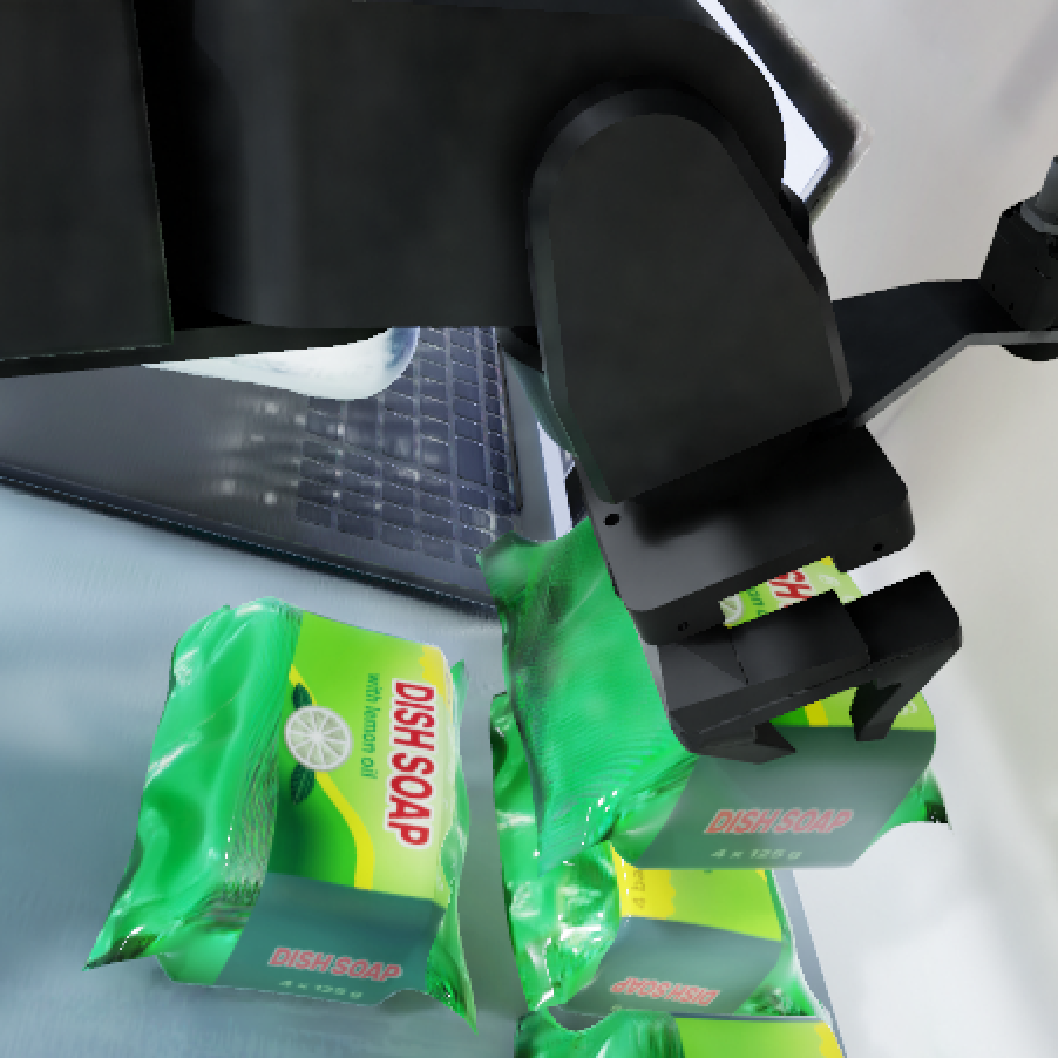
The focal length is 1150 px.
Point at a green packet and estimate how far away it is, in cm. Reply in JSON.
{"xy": [245, 862], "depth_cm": 30.8}
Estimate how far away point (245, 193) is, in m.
0.195
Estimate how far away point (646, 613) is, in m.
0.248
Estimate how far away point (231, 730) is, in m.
0.347
